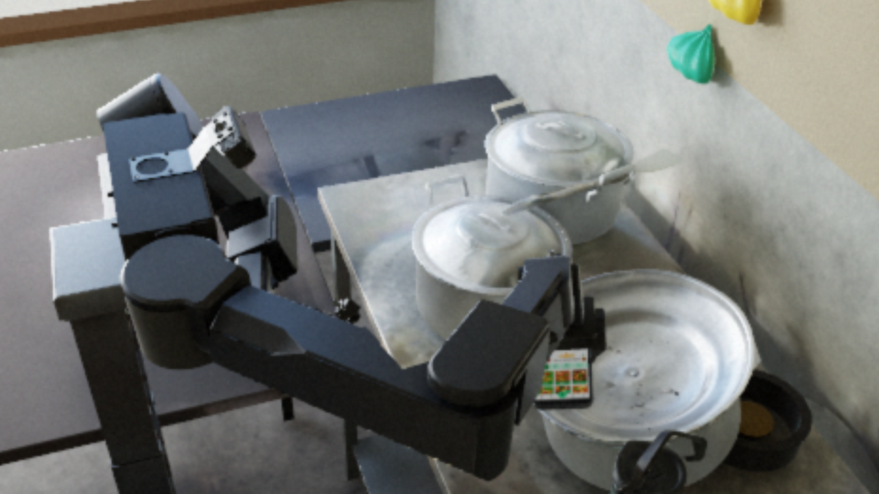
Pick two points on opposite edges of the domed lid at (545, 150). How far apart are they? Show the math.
Physical size ≈ 27.1 cm
Opposite edges: (486, 150), (633, 150)
Apparent size = 633 − 486 = 147 px
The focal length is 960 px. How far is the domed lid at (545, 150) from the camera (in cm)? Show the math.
Distance from the camera = focal length × physical size / apparent size = 960 × 27.1 / 147 = 177.0 cm
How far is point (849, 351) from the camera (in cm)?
154.2
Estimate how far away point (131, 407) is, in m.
1.370
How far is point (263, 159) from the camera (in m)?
2.426
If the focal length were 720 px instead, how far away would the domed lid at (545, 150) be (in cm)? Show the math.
Distance from the camera = focal length × physical size / apparent size = 720 × 27.1 / 147 = 132.7 cm
